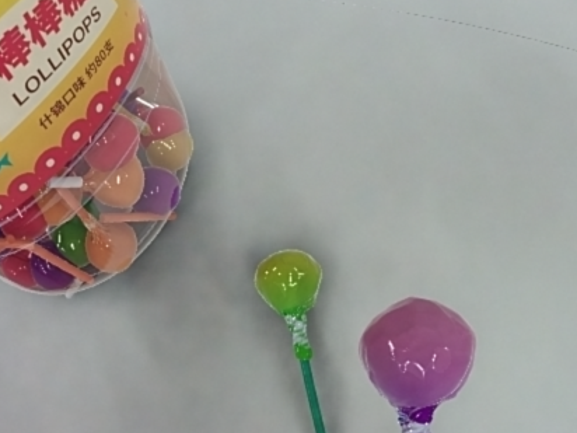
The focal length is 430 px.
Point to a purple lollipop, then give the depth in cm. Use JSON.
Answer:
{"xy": [399, 355], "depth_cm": 8.3}

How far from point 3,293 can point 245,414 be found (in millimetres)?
159

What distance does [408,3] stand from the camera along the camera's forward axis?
0.267 meters

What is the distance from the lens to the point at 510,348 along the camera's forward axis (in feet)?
0.503

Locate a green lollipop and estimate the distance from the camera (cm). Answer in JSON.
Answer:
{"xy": [293, 275], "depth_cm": 16.1}

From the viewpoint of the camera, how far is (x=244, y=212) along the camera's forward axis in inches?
8.23

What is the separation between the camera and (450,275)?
174 millimetres

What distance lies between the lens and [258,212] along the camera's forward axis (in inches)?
8.17

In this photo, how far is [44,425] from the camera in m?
0.175

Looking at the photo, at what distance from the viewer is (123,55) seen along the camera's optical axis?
5.69 inches

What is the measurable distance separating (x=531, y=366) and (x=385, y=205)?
0.318ft

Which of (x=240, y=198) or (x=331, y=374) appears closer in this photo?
(x=331, y=374)

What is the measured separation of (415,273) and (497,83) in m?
0.127

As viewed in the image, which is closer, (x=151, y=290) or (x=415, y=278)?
(x=415, y=278)

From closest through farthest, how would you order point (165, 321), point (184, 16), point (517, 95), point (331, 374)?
point (331, 374) < point (165, 321) < point (517, 95) < point (184, 16)

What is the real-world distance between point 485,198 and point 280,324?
0.358 ft

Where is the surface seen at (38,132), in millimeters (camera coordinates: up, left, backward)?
(24, 81, -122)

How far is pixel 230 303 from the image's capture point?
188mm

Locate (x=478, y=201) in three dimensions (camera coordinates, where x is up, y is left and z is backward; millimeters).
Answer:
(6, -87, -187)
